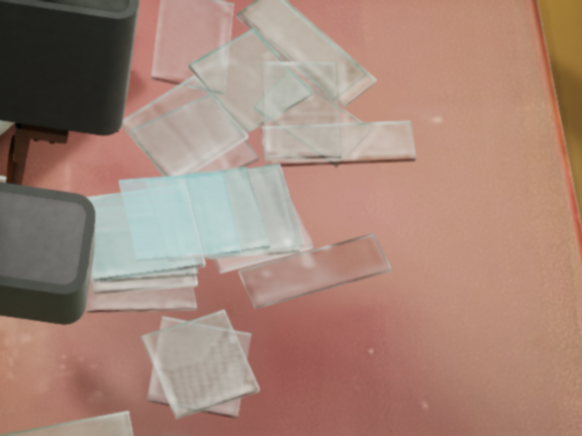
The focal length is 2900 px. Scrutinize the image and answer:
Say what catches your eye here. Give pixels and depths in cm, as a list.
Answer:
- piled clear plate [229, 78]: 162.9 cm
- clear square [186, 356]: 155.2 cm
- clear rectangular plate [160, 300]: 156.9 cm

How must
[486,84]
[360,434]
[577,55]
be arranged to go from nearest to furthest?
1. [360,434]
2. [486,84]
3. [577,55]

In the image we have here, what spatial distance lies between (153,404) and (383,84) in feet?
0.780

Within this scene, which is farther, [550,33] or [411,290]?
[550,33]

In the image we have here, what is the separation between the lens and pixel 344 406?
5.112 ft

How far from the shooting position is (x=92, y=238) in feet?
4.296

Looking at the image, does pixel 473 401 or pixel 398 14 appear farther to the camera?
pixel 398 14

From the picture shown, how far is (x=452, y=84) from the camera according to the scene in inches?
65.02

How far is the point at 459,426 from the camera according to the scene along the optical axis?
1560 millimetres

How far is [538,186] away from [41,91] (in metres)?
0.338

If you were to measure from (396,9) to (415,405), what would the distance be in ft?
0.805

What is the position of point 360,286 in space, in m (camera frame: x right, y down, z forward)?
(0.038, 0.037, 1.590)

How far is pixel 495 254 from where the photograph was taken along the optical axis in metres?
1.607

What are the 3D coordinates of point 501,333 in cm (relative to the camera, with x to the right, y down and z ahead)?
(11.5, 6.3, 158.6)

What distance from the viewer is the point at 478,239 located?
161.0 centimetres

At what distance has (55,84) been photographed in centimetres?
141.3

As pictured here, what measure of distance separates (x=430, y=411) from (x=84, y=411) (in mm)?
186

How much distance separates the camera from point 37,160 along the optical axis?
5.259 ft
